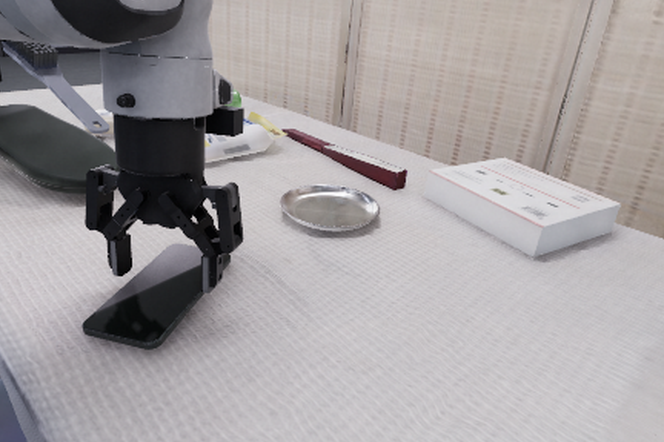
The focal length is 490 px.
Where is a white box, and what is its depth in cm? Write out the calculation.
Pixel: (529, 203)
Edge pixels: (428, 172), (594, 237)
Size in pixels = sqrt((594 - 428)^2 + (237 - 172)^2) = 178 px
True size ≈ 23.9 cm
Distance = focal length * true size / size in pixels = 490 * 23.9 / 178 = 65.8 cm
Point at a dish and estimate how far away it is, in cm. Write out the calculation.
Pixel: (341, 214)
Edge pixels: (281, 207), (379, 207)
Size in pixels = 379 - 281 = 98 px
True size ≈ 13.6 cm
Distance = focal length * true size / size in pixels = 490 * 13.6 / 98 = 68.0 cm
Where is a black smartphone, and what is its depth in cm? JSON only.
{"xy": [171, 292], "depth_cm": 47.5}
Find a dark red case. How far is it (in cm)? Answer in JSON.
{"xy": [383, 169], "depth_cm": 78.3}
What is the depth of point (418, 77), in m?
1.07
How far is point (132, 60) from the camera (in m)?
0.37
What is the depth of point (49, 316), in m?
0.44
